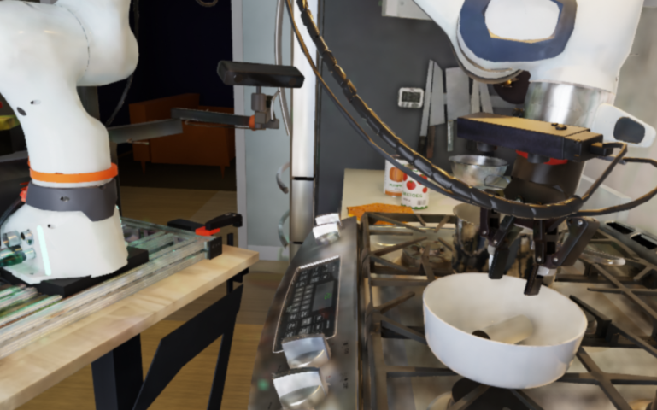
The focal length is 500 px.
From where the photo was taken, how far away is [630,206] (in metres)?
0.377

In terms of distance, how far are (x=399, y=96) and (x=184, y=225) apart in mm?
906

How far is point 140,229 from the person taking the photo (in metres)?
1.061

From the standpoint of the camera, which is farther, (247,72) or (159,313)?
(247,72)

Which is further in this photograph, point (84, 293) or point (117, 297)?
point (117, 297)

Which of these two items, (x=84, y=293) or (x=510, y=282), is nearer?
(x=510, y=282)

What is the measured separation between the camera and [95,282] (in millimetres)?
790

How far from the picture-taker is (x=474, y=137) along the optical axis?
52.2 cm

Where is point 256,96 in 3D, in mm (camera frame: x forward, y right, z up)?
(1032, -142, 217)

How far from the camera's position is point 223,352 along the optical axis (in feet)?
3.418

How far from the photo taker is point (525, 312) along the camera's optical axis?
0.626 m

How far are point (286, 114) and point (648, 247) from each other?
1.557m

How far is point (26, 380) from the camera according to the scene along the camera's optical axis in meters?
0.609

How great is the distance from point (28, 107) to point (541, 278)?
69.2 cm

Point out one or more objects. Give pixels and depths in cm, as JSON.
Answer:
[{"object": "range knob", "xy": [296, 383], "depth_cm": 52.9}]

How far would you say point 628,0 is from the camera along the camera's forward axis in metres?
0.484

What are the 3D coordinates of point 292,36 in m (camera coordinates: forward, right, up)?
(1.726, -0.116, 0.561)

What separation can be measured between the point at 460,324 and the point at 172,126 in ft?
2.760
